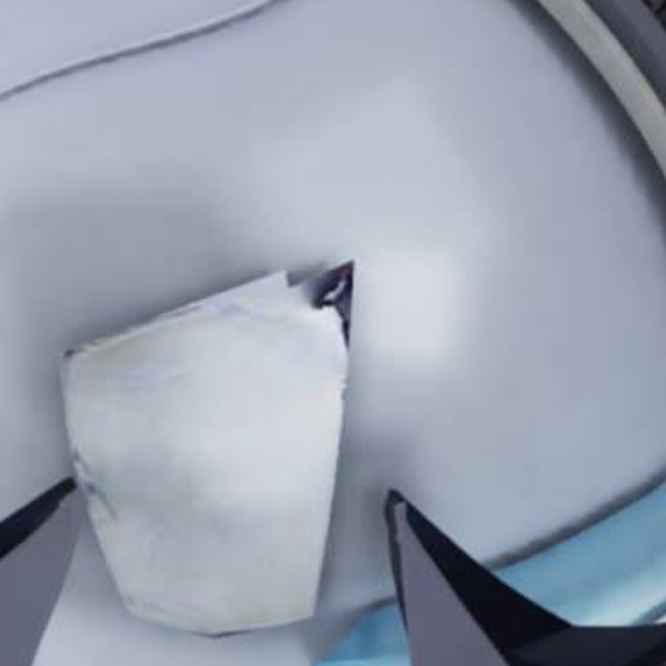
> need distance the white rectangular slab at column 193, row 533 to the spot at pixel column 571, row 571
Report lengths in centimetres.
13.0
> How far back from the lens is the white rectangular slab at column 193, row 533, in centimetres?
10.3
> What is the depth value of the spot at pixel column 263, row 573, in centimetres?
10.9
